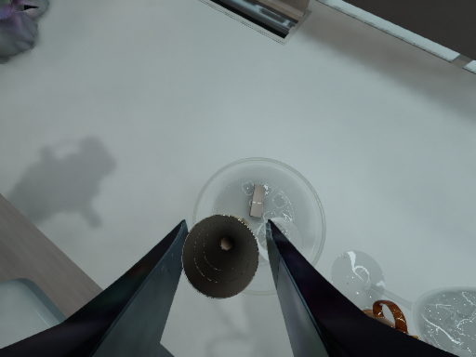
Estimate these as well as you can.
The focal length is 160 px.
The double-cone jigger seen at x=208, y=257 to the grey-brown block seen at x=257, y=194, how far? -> Around 153 mm.
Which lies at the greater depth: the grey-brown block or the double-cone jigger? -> The grey-brown block.
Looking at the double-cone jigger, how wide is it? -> Around 44 mm.
